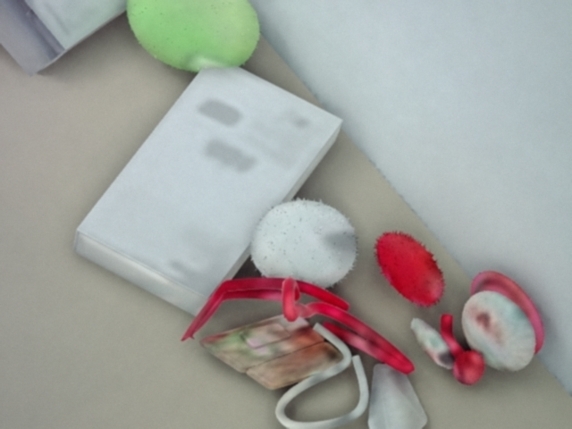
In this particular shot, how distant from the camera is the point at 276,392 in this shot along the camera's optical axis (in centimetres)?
76.6

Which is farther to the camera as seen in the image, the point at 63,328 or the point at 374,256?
the point at 374,256

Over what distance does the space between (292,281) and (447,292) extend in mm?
141

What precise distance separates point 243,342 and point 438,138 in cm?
19.4

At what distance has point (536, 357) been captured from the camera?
0.831 meters

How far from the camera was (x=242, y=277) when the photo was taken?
32.04 inches

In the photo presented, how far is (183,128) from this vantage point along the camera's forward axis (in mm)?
850

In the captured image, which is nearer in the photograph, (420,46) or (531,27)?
(531,27)

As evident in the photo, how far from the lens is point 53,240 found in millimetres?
796

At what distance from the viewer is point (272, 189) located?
834 millimetres

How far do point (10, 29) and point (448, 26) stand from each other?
30.8cm

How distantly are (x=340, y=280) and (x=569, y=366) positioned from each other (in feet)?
0.519

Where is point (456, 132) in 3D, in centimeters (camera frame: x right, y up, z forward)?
(11.1, 5.3, 82.4)

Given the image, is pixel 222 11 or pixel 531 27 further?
pixel 222 11

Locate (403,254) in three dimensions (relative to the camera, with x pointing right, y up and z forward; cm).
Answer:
(7.6, -2.6, 81.2)

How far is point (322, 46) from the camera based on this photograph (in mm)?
910

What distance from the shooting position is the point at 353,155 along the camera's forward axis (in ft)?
2.965
